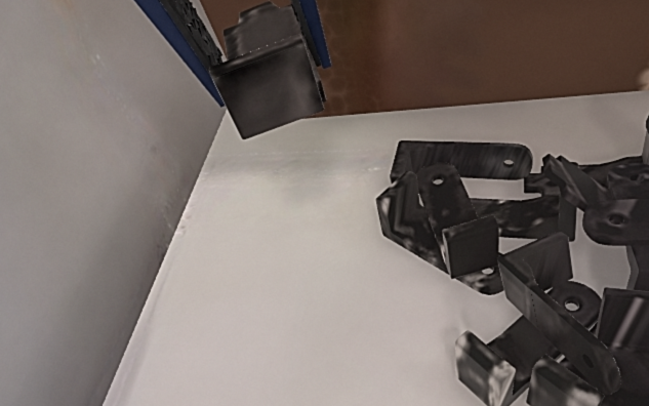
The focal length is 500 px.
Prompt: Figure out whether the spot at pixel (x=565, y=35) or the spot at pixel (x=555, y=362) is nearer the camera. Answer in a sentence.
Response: From the camera's viewpoint, the closer of the spot at pixel (x=555, y=362) and the spot at pixel (x=565, y=35) is the spot at pixel (x=555, y=362).

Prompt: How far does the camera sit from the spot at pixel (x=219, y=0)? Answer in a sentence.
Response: The depth of the spot at pixel (x=219, y=0) is 15.5 in.

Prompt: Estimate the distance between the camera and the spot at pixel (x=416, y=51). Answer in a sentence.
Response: Measured from the camera, the spot at pixel (x=416, y=51) is 15.2 in away.

